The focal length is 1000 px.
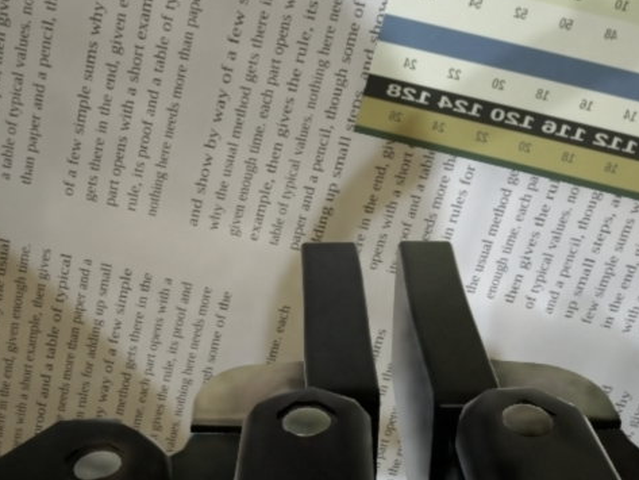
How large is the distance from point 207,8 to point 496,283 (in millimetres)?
80

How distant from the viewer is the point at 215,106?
19.0 cm

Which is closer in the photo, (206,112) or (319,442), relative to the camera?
(319,442)

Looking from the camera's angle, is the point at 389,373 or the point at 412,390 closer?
the point at 412,390

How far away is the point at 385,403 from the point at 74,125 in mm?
89

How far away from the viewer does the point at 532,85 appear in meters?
0.187

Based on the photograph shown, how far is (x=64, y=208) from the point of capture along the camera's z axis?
0.650ft

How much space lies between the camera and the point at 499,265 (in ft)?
0.669

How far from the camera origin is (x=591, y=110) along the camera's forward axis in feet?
0.619

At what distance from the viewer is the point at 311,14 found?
183mm

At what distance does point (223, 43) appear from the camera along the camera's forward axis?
18.5 cm

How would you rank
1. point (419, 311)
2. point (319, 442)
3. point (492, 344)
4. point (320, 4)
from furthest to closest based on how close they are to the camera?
point (492, 344), point (320, 4), point (419, 311), point (319, 442)

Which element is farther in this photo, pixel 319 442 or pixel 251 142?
pixel 251 142

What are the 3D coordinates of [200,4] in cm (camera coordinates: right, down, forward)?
(-2.2, -4.3, 18.2)

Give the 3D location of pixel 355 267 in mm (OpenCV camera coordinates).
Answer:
(4, 3, 123)

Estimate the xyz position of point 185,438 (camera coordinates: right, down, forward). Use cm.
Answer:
(-3.0, 4.5, 22.3)

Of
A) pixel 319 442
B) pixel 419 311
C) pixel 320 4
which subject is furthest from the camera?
pixel 320 4

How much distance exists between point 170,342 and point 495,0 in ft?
0.316

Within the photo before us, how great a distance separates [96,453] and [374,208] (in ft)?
0.395

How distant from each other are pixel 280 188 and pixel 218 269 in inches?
0.88

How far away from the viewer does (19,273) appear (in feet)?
0.670

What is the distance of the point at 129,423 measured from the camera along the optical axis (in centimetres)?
22.1
